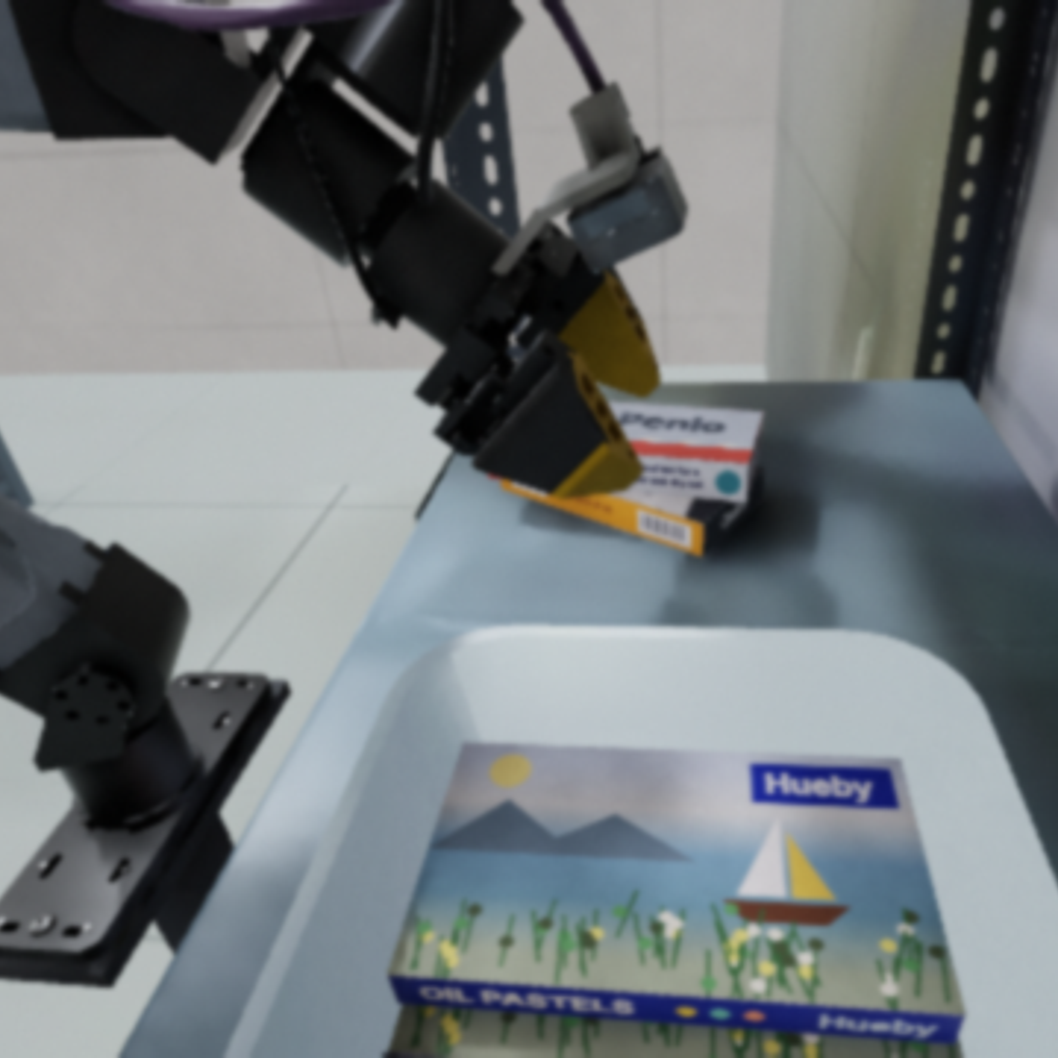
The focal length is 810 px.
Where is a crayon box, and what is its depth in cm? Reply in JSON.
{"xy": [618, 921], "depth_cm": 23.6}
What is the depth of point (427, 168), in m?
0.303
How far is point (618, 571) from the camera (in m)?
0.445
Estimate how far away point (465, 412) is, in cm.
34.1
